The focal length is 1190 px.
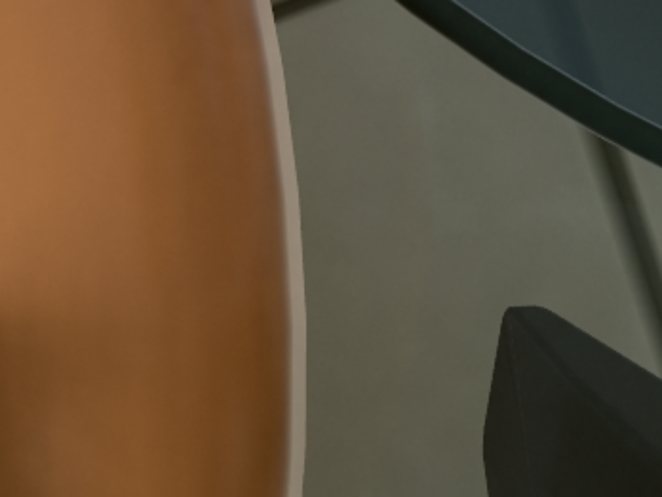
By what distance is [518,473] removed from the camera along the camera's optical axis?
0.083m

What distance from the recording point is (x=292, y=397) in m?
0.090

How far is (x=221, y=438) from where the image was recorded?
83 mm

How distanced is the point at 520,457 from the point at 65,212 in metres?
0.036

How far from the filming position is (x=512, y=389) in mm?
85

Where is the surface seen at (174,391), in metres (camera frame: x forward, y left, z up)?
(0.083, 0.011, -0.010)

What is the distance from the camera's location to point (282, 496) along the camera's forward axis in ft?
0.291

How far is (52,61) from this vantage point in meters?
0.082

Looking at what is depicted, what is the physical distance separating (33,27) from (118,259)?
0.017 meters

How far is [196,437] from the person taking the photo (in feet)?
0.273

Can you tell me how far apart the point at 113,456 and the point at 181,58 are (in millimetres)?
28

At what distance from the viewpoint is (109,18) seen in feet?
0.266

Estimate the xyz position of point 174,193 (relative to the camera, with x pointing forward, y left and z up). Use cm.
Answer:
(8.2, 1.1, 0.4)

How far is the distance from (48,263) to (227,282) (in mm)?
13

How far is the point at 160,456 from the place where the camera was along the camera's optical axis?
83 millimetres

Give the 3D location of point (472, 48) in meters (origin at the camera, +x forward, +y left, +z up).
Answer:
(0.094, -0.011, 0.015)
